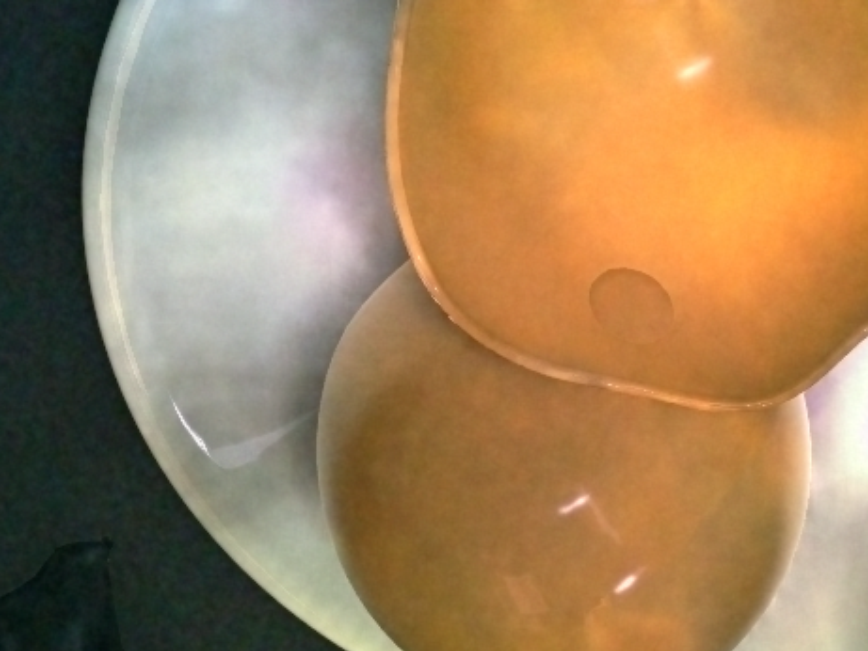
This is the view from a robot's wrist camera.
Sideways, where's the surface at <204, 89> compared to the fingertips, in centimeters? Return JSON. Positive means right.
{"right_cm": -2.4}
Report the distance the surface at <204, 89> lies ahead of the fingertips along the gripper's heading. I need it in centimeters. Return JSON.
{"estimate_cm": 1.8}
